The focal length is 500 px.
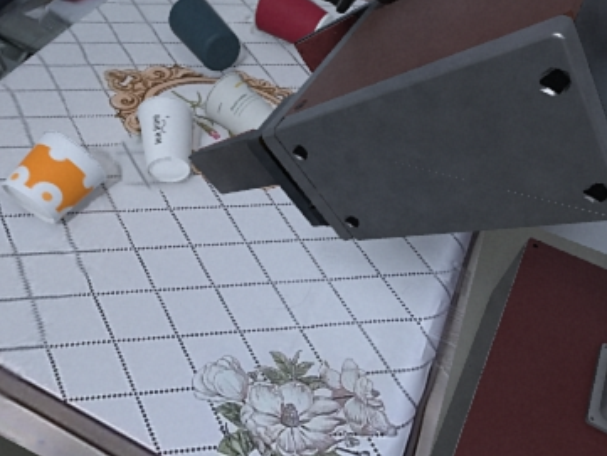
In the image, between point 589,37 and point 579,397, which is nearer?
point 589,37

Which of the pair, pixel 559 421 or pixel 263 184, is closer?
pixel 263 184

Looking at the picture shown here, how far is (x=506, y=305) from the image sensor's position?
3.345 ft

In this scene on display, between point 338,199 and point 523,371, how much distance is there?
3.076 ft

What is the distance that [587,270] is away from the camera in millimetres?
1079

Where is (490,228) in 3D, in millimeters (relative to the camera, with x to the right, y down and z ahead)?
(46, 0, 121)

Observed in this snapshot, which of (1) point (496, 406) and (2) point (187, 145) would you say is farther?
(1) point (496, 406)

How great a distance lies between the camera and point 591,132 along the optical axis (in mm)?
89

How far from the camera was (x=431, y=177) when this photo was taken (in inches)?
4.66

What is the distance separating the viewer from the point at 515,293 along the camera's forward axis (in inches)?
40.84

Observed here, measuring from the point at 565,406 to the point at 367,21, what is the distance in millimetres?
956

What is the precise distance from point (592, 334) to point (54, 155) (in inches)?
39.62

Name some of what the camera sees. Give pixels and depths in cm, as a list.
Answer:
- dark teal cup (195,27): 75.4 cm
- red paper cup (288,14): 78.7 cm
- white paper cup (162,147): 61.5 cm

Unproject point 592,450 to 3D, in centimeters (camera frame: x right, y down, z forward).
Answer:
(51.9, 39.8, 84.5)

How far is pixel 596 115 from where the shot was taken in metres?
0.088

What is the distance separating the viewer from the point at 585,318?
1.004 m

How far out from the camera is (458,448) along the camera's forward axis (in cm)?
84.4

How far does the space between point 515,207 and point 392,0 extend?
0.279 feet
